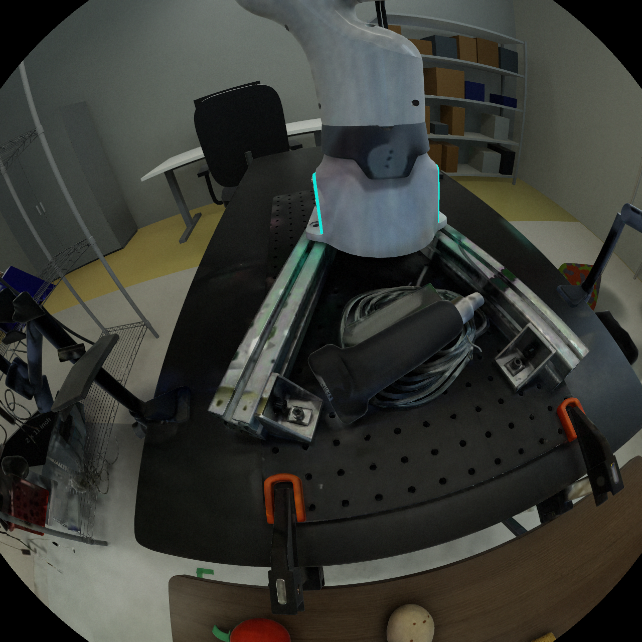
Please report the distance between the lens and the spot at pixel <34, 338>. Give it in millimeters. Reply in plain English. I'd say 134 mm.
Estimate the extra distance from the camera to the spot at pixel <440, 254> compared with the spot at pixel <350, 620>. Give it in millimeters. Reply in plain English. 185 mm behind.
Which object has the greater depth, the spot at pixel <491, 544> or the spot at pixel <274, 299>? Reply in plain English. I think the spot at pixel <491, 544>.
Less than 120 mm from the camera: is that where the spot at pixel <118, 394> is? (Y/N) N.
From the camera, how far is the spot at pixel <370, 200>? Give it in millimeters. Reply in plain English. That's 248 mm.
